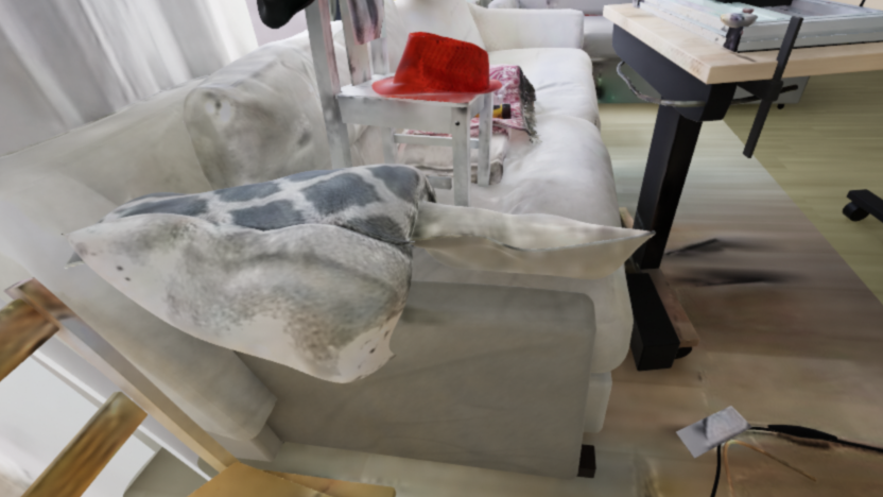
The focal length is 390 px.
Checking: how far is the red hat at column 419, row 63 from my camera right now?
700 millimetres
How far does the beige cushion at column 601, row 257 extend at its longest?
269 millimetres
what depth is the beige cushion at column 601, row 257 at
446 millimetres
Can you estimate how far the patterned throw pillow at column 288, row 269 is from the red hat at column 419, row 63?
463 millimetres
